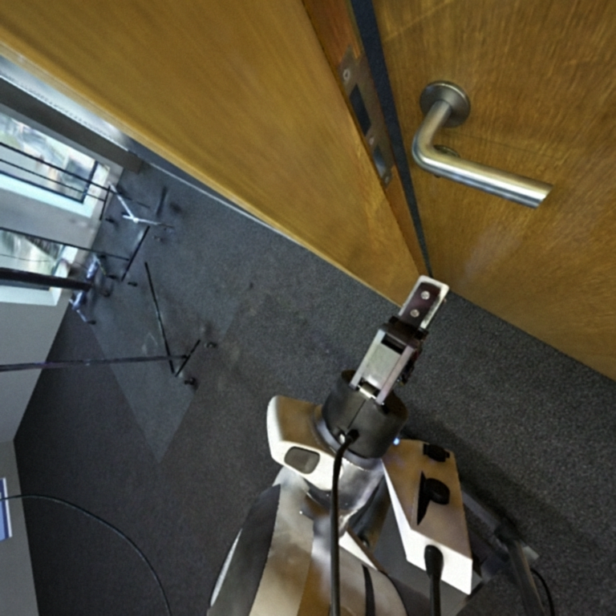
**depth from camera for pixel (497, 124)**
213 mm

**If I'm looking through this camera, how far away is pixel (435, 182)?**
355 mm

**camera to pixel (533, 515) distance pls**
867 mm

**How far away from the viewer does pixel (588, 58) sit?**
141 mm

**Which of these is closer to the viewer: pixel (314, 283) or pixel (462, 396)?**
pixel (462, 396)

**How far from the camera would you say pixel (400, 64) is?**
216 mm

